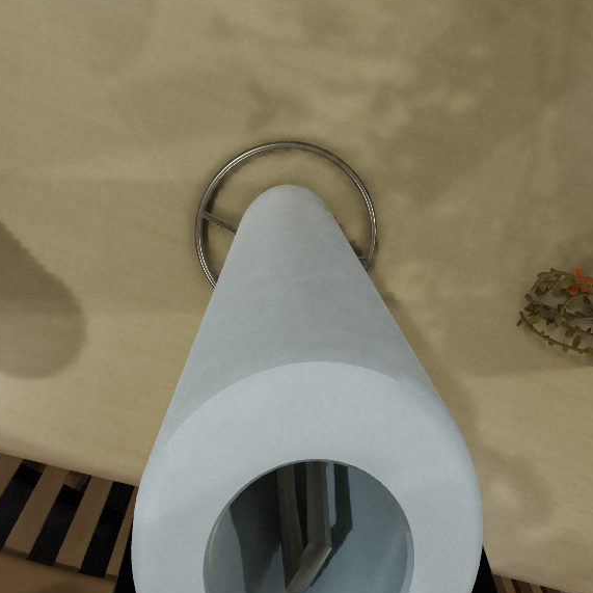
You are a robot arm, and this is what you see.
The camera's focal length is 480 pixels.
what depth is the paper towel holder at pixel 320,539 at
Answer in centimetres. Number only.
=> 9.5
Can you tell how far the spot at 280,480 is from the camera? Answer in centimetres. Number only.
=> 13.1
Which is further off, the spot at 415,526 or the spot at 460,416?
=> spot at 460,416
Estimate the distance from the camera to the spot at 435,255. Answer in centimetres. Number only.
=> 37.3
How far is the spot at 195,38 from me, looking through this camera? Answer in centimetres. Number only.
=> 31.0
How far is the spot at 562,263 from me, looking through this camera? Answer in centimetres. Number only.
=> 38.2
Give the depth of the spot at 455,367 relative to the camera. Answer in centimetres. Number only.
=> 41.0
